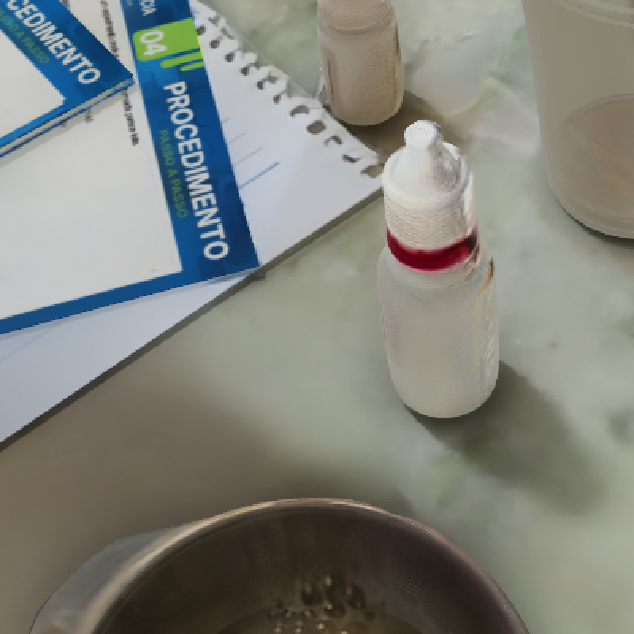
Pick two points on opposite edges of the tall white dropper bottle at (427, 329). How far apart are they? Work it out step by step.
Real span: about 2.6 cm
Endpoints: (383, 334), (498, 322)
Span in the image = sqrt((498 - 383)^2 + (334 - 322)^2) = 116 px
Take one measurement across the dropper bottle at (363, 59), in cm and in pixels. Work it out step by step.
Real span: about 2.1 cm
Endpoints: (322, 65), (400, 55)
Span in the image = sqrt((400 - 322)^2 + (65 - 55)^2) = 79 px
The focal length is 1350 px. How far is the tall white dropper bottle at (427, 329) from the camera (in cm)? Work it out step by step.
Distance = focal length * real span / span in the image = 1350 * 2.6 / 116 = 30.3 cm
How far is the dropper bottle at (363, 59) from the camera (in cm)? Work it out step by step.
Distance = focal length * real span / span in the image = 1350 * 2.1 / 79 = 35.9 cm
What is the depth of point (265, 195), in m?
0.363
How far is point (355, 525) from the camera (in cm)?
27.5
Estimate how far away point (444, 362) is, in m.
0.297
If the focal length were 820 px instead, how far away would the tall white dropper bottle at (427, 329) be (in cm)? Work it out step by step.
Distance = focal length * real span / span in the image = 820 * 2.6 / 116 = 18.4 cm
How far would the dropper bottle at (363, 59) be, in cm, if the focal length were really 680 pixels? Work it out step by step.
Distance = focal length * real span / span in the image = 680 * 2.1 / 79 = 18.1 cm
